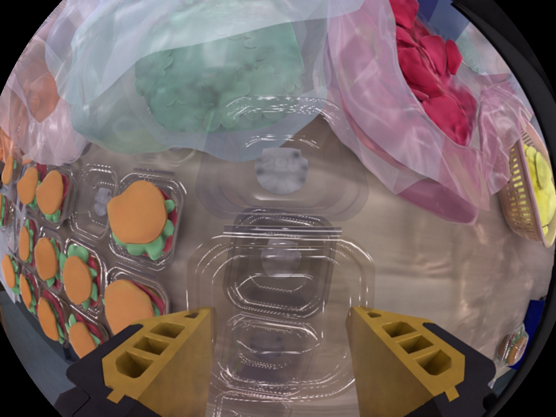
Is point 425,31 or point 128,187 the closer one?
point 128,187

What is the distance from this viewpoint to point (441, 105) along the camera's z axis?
15.3cm

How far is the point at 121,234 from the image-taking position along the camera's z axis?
5.30 inches

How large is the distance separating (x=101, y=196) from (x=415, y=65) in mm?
385

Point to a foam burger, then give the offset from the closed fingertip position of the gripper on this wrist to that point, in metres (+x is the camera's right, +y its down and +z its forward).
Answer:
(77, 282), offset (-0.202, 0.023, 0.041)

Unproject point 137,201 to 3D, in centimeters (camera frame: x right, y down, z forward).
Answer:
(-11.4, -0.6, 14.0)

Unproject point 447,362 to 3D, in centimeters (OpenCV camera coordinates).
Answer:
(5.0, 4.6, 3.4)

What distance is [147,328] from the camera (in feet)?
0.182

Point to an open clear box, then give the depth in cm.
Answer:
(257, 286), 9.9 cm

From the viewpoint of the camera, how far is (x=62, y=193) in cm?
14.8

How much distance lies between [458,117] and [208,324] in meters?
0.283

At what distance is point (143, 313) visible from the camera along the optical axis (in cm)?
12.9

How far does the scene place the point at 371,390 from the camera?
51 mm

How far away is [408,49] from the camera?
153 millimetres

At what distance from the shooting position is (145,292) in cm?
14.3

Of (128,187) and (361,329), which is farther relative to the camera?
(128,187)

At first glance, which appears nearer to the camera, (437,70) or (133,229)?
(133,229)

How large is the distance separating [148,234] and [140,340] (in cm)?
10.9

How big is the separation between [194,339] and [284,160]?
104mm
